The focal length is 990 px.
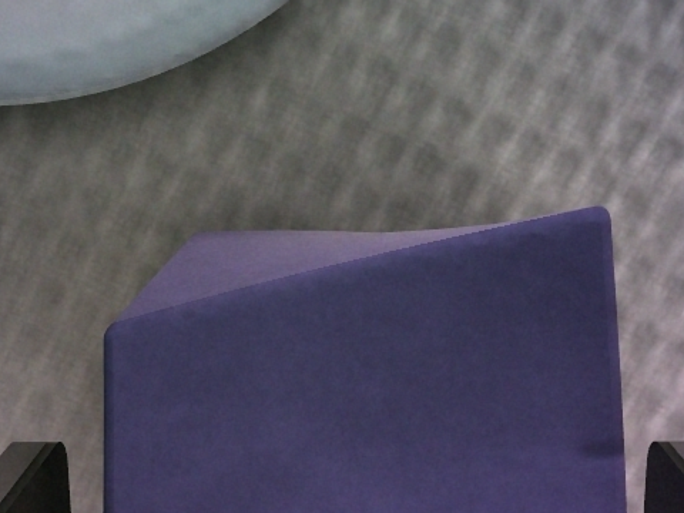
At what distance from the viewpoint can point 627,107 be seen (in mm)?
184

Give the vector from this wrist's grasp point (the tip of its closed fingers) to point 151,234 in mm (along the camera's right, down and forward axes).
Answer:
(-39, -39, 37)

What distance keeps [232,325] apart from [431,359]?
2.5cm

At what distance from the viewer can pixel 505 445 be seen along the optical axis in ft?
0.403

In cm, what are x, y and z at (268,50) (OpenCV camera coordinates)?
(-1.4, -3.8, 18.2)

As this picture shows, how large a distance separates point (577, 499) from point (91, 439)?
0.355 ft

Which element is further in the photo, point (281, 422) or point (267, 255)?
point (267, 255)

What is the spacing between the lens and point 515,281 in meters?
0.119

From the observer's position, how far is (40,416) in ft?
0.644

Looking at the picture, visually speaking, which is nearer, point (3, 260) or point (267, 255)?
point (267, 255)

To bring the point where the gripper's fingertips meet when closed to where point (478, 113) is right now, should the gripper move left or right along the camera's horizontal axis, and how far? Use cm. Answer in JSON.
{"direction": "right", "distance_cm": 2.3}

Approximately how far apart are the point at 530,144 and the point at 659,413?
0.196 feet

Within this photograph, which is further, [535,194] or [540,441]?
[535,194]

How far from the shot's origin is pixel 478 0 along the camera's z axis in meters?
0.180

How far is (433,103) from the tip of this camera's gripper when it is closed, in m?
0.073

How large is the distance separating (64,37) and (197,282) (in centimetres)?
5.6

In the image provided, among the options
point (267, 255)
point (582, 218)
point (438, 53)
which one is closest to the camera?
point (582, 218)

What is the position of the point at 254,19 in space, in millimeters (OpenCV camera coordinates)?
(-14, -39, 162)

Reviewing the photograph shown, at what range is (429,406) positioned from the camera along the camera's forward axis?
122mm

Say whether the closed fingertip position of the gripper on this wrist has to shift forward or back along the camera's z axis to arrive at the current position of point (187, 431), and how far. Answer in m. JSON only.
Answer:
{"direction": "back", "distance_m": 0.029}

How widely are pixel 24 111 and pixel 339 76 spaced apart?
0.060 meters

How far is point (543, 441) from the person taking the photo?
12.2cm

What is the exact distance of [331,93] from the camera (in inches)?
7.21

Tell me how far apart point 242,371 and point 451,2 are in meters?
0.090

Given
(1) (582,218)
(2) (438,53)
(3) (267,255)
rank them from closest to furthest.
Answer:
1. (1) (582,218)
2. (3) (267,255)
3. (2) (438,53)

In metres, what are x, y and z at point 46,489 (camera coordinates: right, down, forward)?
(-0.041, 0.032, 0.135)

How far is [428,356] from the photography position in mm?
121
